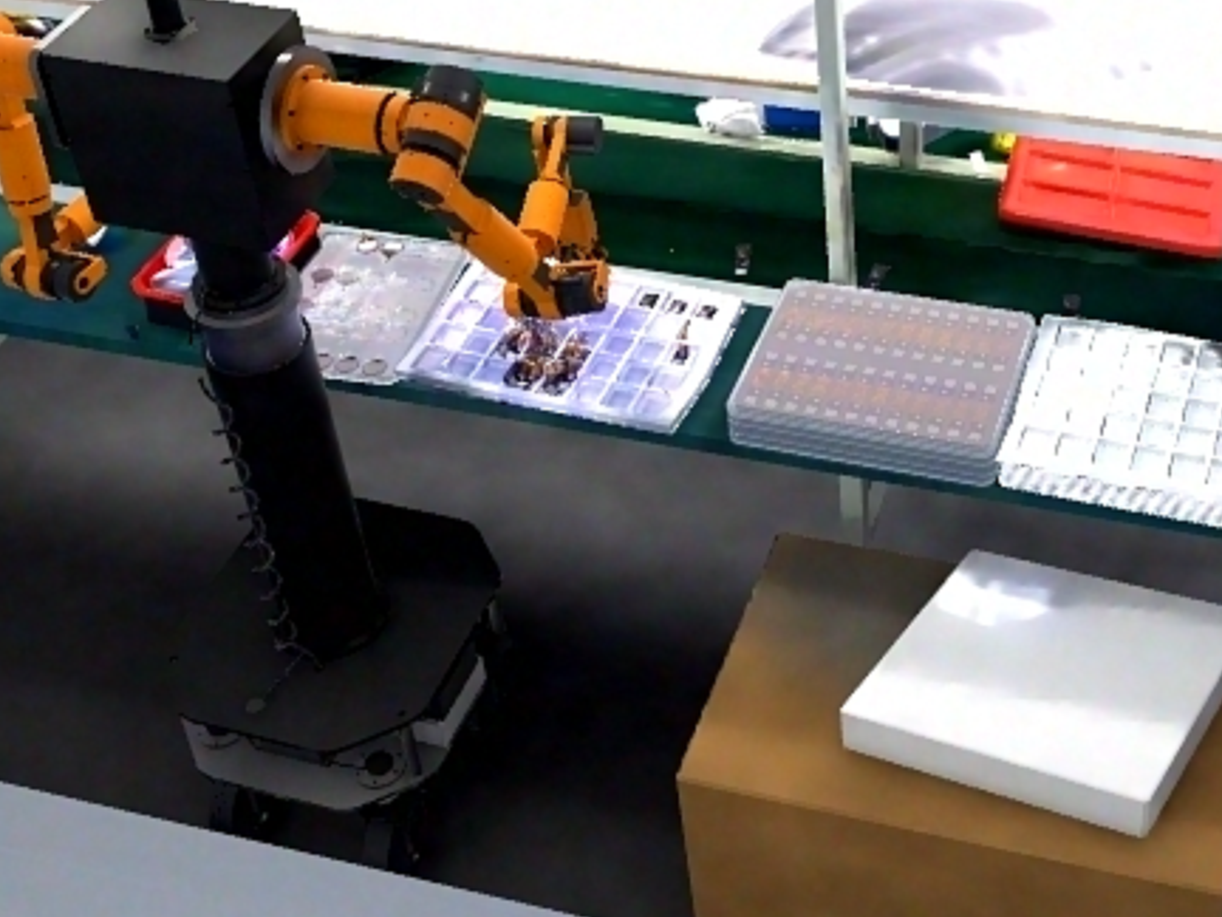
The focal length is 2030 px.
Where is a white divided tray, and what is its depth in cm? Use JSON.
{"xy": [620, 346], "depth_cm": 324.7}
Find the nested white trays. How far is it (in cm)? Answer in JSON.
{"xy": [1155, 457], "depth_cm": 291.2}
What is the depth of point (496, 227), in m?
2.655
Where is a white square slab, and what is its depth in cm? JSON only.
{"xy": [1011, 680], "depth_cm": 284.5}
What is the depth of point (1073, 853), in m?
2.709
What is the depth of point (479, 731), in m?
3.598
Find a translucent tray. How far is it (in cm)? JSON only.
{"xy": [799, 349], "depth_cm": 309.7}
